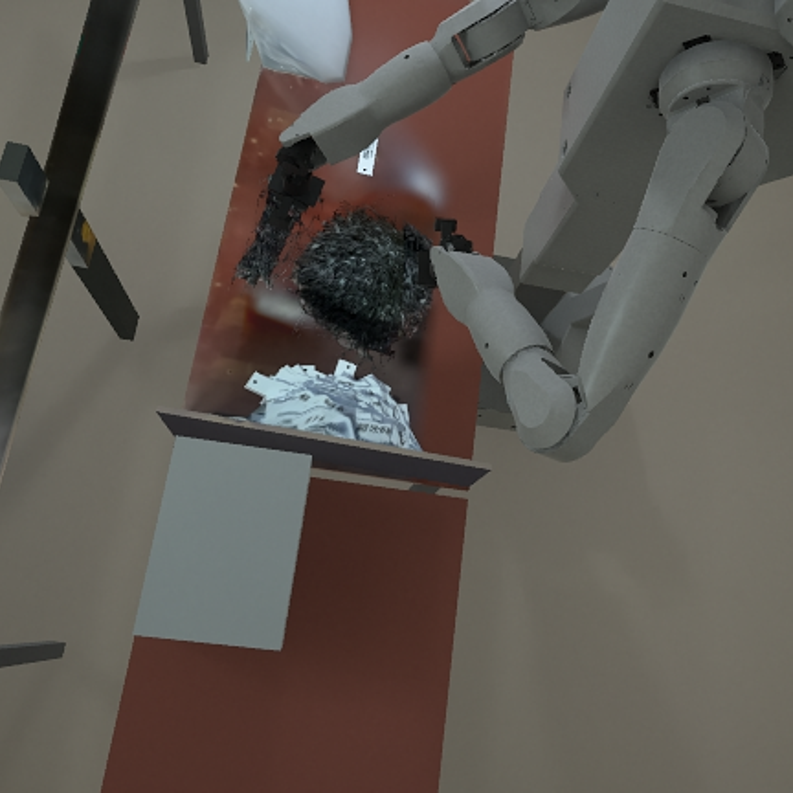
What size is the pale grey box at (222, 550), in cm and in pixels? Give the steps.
Physical span ≈ 32.4 cm
Edge pixels: (207, 642), (240, 444)
Span in the image = √((240 - 207)² + (642 - 444)²) = 201 px
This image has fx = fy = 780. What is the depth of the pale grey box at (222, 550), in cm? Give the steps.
Distance from the camera = focal length × physical span / span in the image = 780 × 32.4 / 201 = 125.7 cm
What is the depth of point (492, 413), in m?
2.296
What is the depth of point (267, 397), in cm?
160.4
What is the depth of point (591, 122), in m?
1.231
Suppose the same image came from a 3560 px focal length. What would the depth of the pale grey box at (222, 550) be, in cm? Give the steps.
Distance from the camera = focal length × physical span / span in the image = 3560 × 32.4 / 201 = 573.9 cm
